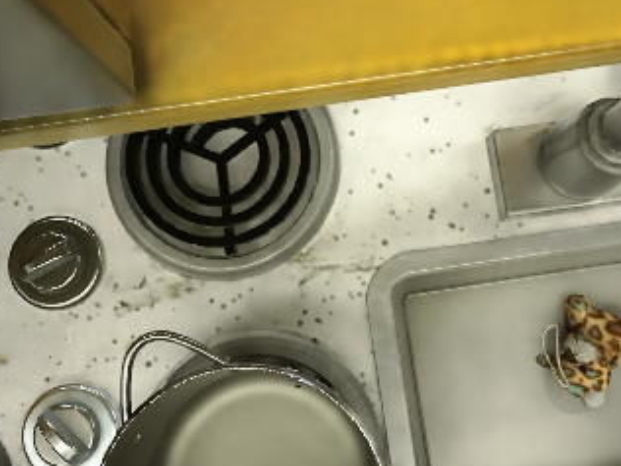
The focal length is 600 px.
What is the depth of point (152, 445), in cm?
30.1
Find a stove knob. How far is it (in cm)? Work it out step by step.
Pixel: (73, 437)
Edge pixels: (33, 434), (99, 434)
Span in pixels = 99 - 33 = 66 px
Physical span: about 3.5 cm
Distance = focal length * physical span / span in pixels = 600 * 3.5 / 66 = 31.8 cm
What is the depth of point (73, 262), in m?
0.33
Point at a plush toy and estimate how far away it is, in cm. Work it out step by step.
Pixel: (570, 360)
Edge pixels: (562, 385), (604, 311)
Span in pixels = sqrt((604 - 562)^2 + (385 - 311)^2) = 85 px
Physical span: about 5.7 cm
Distance = focal length * physical span / span in pixels = 600 * 5.7 / 85 = 40.2 cm
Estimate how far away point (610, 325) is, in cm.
38.5
